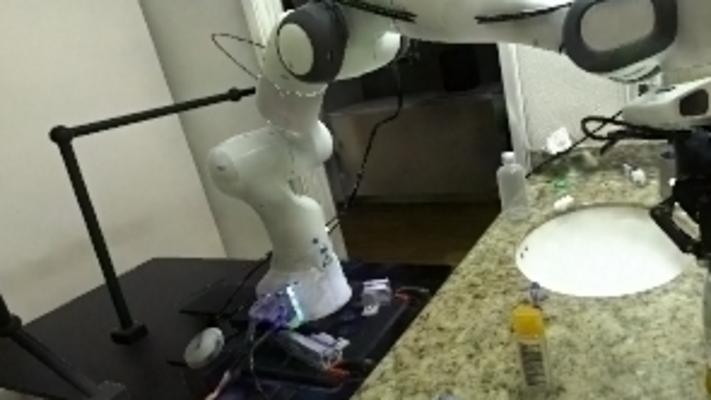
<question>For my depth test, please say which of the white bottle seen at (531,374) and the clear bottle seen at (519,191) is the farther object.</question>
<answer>clear bottle</answer>
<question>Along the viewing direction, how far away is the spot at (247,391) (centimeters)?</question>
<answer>96.6</answer>
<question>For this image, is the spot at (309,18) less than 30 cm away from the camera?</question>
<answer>no</answer>
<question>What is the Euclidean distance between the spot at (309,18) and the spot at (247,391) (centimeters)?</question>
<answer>69.9</answer>
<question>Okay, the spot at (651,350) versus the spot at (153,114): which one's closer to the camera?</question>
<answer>spot at (651,350)</answer>
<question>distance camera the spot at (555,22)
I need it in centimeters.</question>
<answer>54.8</answer>
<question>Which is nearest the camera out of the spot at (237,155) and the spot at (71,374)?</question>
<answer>spot at (237,155)</answer>
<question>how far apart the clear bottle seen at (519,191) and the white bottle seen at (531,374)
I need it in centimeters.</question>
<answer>56.8</answer>
